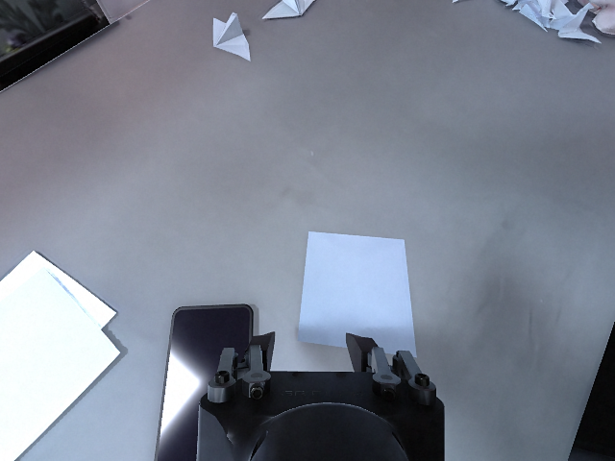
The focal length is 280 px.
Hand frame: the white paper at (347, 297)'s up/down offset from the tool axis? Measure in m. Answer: Approximately 0.023 metres up.
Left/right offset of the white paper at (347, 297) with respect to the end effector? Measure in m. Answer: It comes to 0.035 metres right.
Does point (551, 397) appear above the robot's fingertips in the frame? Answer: No.
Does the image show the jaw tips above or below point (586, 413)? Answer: The jaw tips appear above point (586, 413) in the image.
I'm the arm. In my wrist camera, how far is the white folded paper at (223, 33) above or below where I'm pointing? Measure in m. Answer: Should be 0.347 metres up.
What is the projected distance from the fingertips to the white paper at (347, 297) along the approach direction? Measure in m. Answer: Estimated 0.036 metres.
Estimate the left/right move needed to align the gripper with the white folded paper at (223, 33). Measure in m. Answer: Maybe 0.108 metres left.
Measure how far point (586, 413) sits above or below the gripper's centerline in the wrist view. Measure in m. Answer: Shift 0.122 metres down to line up.
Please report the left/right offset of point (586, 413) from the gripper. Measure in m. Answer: Should be 0.322 metres right.
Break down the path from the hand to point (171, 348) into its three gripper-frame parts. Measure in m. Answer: 0.114 metres left, 0.014 metres down and 0.015 metres forward to get there.
